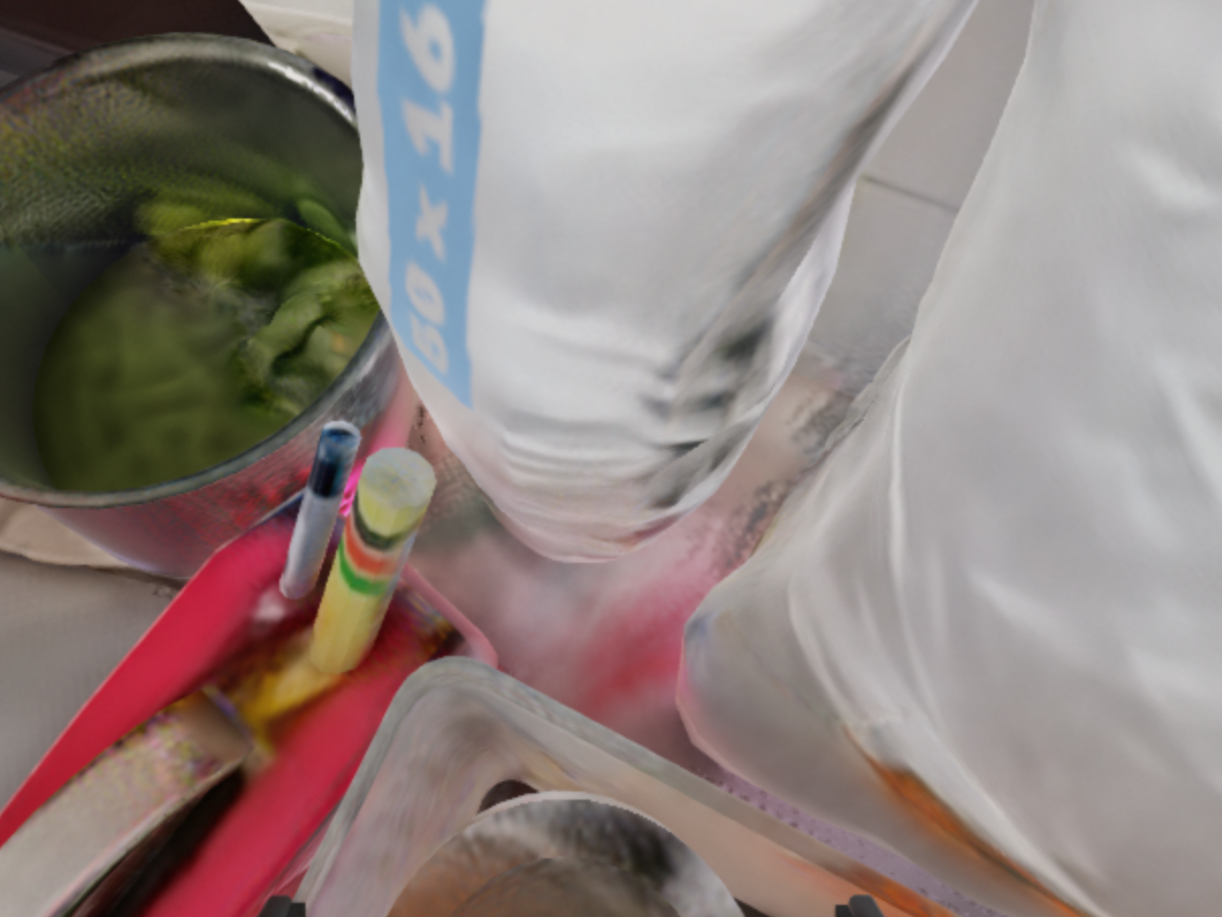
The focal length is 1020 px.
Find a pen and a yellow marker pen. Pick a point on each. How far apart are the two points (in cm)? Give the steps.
Pen: pixel (322, 503), depth ≈ 23.7 cm
Yellow marker pen: pixel (330, 648), depth ≈ 24.2 cm
Difference across the image ≈ 3.5 cm
Depth difference = 24.2 - 23.7 = 0.5 cm
Total distance = sqrt(difference across the image^2 + depth difference^2) = sqrt(3.5^2 + 0.5^2) = 3.5 cm
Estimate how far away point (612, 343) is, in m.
0.180
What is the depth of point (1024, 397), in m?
0.161
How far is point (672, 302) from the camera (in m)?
0.166
